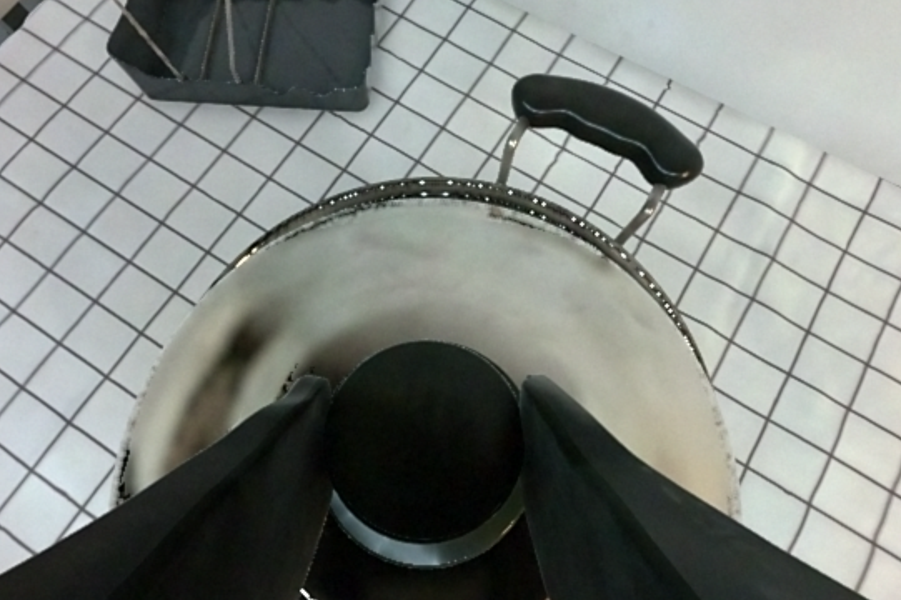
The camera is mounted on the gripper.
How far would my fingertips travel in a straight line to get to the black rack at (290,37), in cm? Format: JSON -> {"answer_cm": 41.1}
